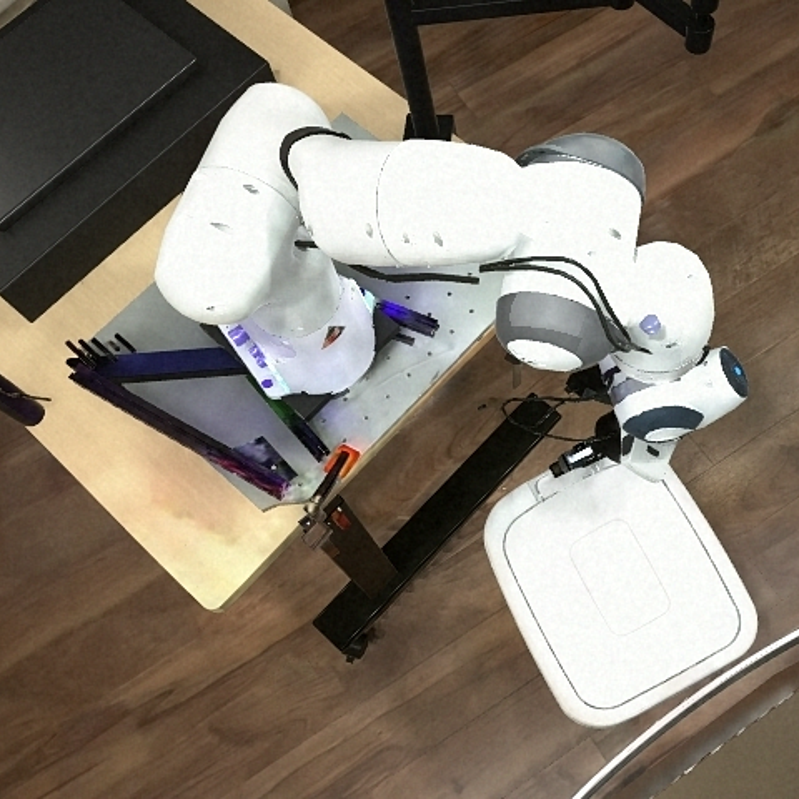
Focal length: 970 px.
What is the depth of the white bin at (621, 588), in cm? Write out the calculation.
True size ≈ 31.9 cm
Edge pixels: (521, 631), (712, 529)
Size in pixels = √((712 − 521)² + (631 − 529)²) = 217 px
Depth = focal length × true size / size in pixels = 970 × 31.9 / 217 = 142.6 cm
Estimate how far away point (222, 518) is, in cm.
121.7
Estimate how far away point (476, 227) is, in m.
0.788
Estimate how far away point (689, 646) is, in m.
1.361
